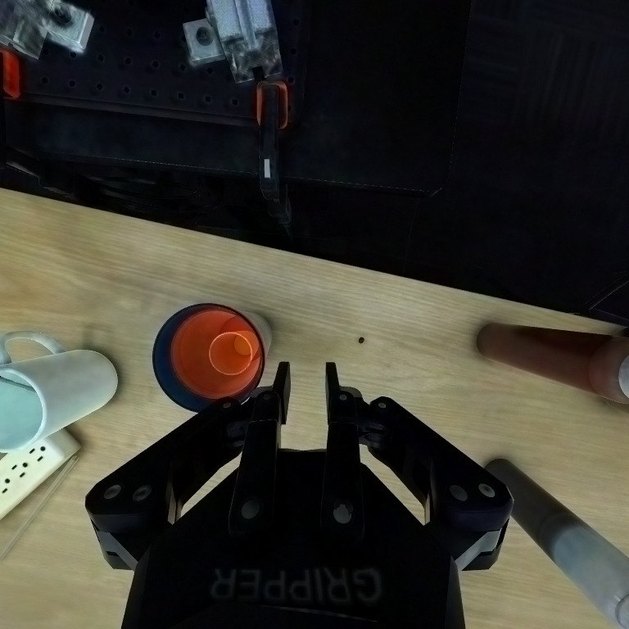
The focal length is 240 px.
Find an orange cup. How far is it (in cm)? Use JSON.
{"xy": [235, 351], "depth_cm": 27.8}
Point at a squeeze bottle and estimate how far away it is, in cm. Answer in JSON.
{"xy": [606, 586], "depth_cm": 18.6}
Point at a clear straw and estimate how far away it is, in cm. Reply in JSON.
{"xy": [51, 489], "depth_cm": 30.5}
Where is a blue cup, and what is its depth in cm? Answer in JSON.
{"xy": [163, 346], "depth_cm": 19.3}
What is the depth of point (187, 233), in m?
0.296
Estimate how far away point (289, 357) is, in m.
0.307
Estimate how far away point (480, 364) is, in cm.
31.2
